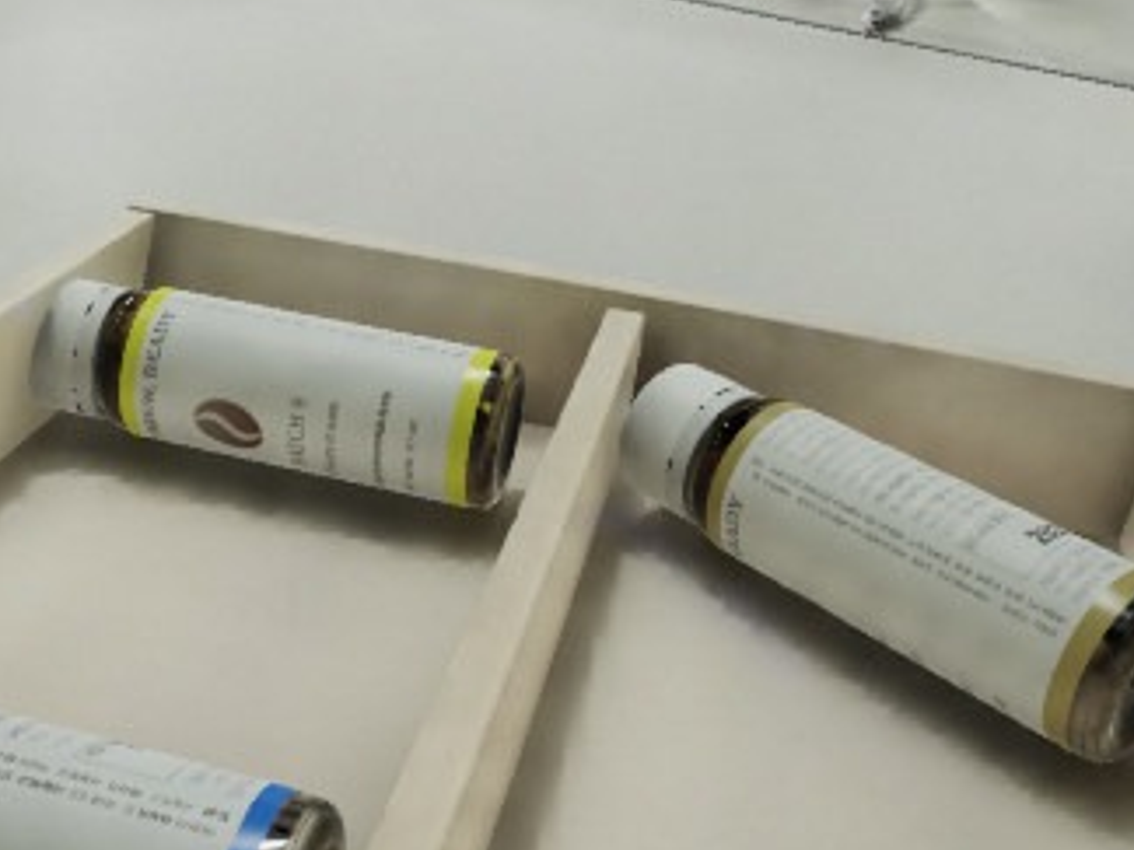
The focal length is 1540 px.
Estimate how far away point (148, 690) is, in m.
0.19
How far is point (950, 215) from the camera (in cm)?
40.2
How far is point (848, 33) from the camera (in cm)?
61.8
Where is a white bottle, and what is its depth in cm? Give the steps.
Pixel: (1006, 592)
Edge pixels: (889, 643), (969, 483)
Size in pixels = √((969 − 889)² + (643 − 483)²) = 179 px
True size ≈ 2.3 cm
Distance = focal length × true size / size in pixels = 1540 × 2.3 / 179 = 19.8 cm
